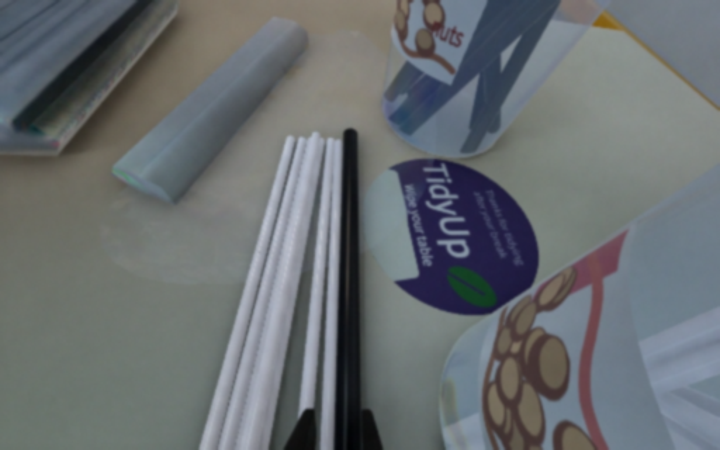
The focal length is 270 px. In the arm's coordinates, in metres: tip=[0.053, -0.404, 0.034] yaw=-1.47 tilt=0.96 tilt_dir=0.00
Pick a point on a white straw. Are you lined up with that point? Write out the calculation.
White straw: pixel (260, 405)
Going straight down, the gripper lands at: (334, 416)
Error right in the picture ≈ -0.029 m
Error up in the picture ≈ 0.003 m
Picture right, in the arm's axes = (cos(yaw), sin(yaw)) = (cos(-1.47), sin(-1.47)) = (0.101, -0.995)
Picture up, in the arm's axes = (-sin(yaw), cos(yaw)) = (0.995, 0.101)
Move = error right × picture right + error up × picture up = -0.029 × (0.101, -0.995) + 0.003 × (0.995, 0.101) = (0.000, 0.029) m
Goal = tip + move = (0.053, -0.404) + (0.000, 0.029) = (0.053, -0.375) m
Length of the move = √(0.000² + 0.029²) = 0.029 m
Lined up (within 0.02 m)? 0.029 ≥ 0.02, so no
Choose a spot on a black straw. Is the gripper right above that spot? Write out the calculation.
Black straw: pixel (352, 425)
Going straight down, the gripper lands at: (334, 416)
Error right in the picture ≈ 0.007 m
Error up in the picture ≈ -0.003 m
Picture right, in the arm's axes = (cos(yaw), sin(yaw)) = (cos(-1.47), sin(-1.47)) = (0.101, -0.995)
Picture up, in the arm's axes = (-sin(yaw), cos(yaw)) = (0.995, 0.101)
Move = error right × picture right + error up × picture up = 0.007 × (0.101, -0.995) + (-0.003) × (0.995, 0.101) = (-0.002, -0.007) m
Goal = tip + move = (0.053, -0.404) + (-0.002, -0.007) = (0.051, -0.411) m
Length of the move = √((-0.002)² + (-0.007)²) = 0.007 m
Lined up (within 0.02 m)? 0.007 < 0.02, so yes
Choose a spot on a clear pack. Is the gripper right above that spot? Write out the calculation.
Clear pack: pixel (193, 184)
Going straight down, the gripper lands at: (334, 416)
Error right in the picture ≈ -0.093 m
Error up in the picture ≈ 0.116 m
Picture right, in the arm's axes = (cos(yaw), sin(yaw)) = (cos(-1.47), sin(-1.47)) = (0.101, -0.995)
Picture up, in the arm's axes = (-sin(yaw), cos(yaw)) = (0.995, 0.101)
Move = error right × picture right + error up × picture up = -0.093 × (0.101, -0.995) + 0.116 × (0.995, 0.101) = (0.106, 0.104) m
Goal = tip + move = (0.053, -0.404) + (0.106, 0.104) = (0.159, -0.300) m
Length of the move = √(0.106² + 0.104²) = 0.148 m
Lined up (within 0.02 m)? 0.148 ≥ 0.02, so no
